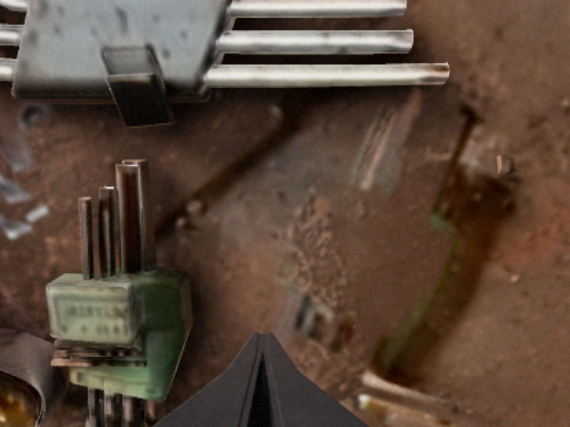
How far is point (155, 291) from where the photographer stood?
122 mm

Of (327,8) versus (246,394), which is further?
(327,8)

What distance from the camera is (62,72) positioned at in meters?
0.114

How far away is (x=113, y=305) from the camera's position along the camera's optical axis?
0.115 m

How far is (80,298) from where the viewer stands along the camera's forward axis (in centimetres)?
11.4

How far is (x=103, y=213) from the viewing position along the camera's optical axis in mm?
116

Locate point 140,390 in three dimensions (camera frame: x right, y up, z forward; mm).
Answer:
(-53, -65, 131)

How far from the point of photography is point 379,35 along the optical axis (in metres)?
0.115

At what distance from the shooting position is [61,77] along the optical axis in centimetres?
11.4

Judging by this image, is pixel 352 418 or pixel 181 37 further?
pixel 181 37

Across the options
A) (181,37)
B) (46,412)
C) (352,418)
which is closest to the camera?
(352,418)

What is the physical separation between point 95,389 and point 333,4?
15.8cm

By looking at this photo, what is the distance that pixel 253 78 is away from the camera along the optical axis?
0.383 ft

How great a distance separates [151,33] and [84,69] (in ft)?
0.082

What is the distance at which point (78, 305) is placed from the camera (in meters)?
0.115

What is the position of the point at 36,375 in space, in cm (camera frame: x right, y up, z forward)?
(-9.4, -6.1, 13.2)

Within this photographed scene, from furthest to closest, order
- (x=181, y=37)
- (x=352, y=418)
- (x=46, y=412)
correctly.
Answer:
(x=46, y=412)
(x=181, y=37)
(x=352, y=418)

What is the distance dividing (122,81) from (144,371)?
9.9 centimetres

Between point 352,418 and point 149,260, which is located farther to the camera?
point 149,260

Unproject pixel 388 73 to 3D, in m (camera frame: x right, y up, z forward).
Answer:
(0.032, 0.044, 0.117)

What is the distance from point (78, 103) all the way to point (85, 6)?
32 millimetres

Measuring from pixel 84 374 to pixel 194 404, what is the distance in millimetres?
95

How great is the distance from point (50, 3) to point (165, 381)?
0.133 metres
